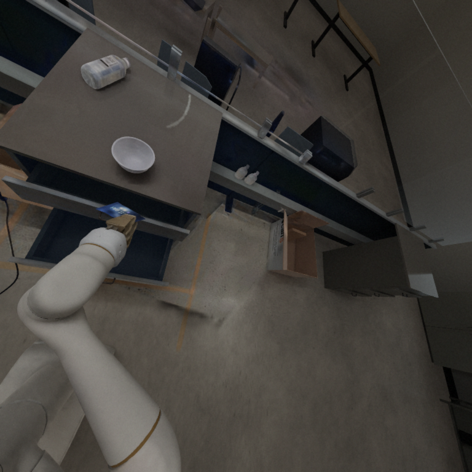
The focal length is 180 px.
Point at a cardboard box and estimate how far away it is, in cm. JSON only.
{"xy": [296, 242], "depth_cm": 221.8}
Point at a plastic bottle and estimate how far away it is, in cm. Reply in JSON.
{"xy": [98, 69], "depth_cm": 64.9}
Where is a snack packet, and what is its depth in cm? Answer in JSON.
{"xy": [114, 208], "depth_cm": 54.1}
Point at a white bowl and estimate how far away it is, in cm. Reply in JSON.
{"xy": [130, 148], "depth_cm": 65.9}
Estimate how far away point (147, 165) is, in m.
0.68
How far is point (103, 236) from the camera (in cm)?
40.2
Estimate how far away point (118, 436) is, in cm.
27.8
